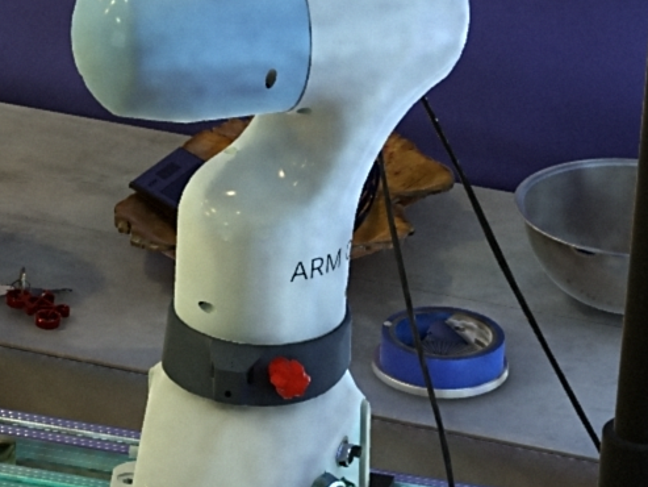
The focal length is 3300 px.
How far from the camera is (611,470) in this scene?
1.715 metres

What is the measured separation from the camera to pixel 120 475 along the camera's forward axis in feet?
7.178

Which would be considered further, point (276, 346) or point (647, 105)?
point (276, 346)

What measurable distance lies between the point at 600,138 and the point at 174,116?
883mm

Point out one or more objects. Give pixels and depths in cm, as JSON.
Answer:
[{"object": "keys", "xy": [40, 299], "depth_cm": 257.7}]

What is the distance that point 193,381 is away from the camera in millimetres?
2082

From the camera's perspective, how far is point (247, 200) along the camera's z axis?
2050 mm

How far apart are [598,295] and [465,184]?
35.1 centimetres

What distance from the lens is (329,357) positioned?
82.40 inches

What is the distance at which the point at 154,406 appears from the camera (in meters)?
2.107

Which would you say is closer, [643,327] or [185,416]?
[643,327]

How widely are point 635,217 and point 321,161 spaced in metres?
0.411

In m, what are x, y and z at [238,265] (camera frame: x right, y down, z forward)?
(-0.053, 0.013, 2.054)

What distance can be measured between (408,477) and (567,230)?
20.47 inches

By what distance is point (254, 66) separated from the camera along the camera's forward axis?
1.990 m

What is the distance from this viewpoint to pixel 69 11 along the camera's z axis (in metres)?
2.930

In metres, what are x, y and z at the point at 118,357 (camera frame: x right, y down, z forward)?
(-0.156, 0.086, 2.516)

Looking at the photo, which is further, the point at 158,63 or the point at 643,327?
the point at 158,63
